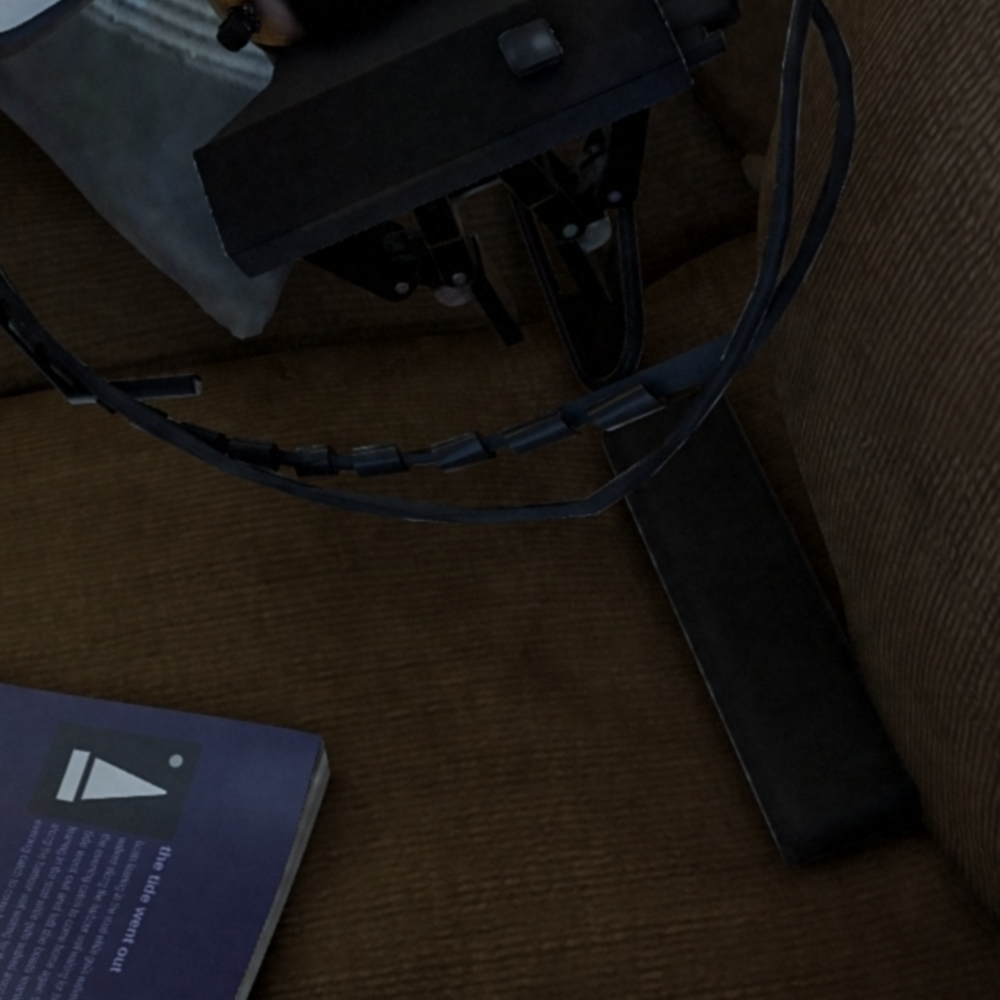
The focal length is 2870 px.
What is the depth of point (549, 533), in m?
1.005
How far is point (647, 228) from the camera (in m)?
1.130
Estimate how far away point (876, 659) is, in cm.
88.1
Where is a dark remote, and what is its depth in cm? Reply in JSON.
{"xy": [705, 518], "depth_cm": 98.8}
